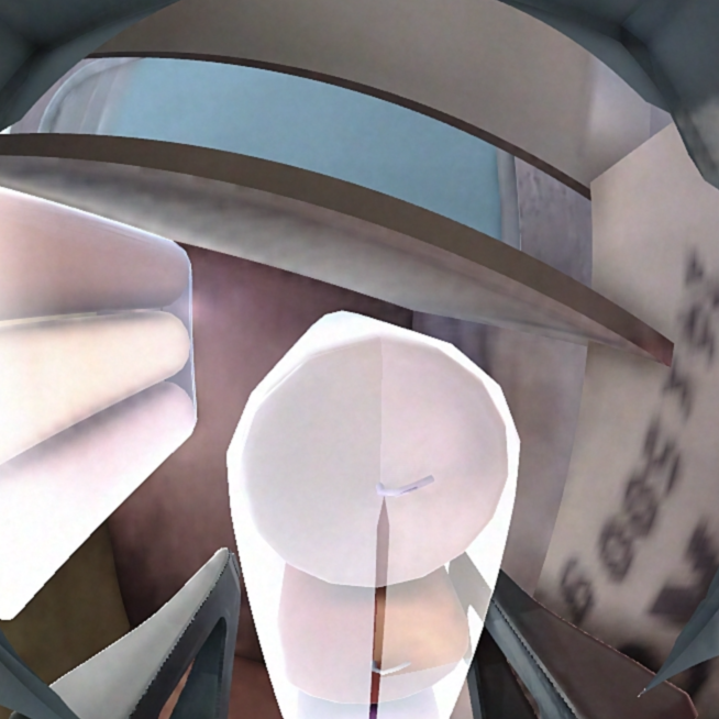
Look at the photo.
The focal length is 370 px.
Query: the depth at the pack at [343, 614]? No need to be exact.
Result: About 0.06 metres.
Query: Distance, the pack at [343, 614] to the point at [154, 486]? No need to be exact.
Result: ~0.26 metres
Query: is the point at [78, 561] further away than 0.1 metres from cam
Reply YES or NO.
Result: YES
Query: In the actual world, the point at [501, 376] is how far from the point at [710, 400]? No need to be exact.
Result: Just about 0.08 metres.
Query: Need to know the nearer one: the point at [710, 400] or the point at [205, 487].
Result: That's the point at [710, 400].
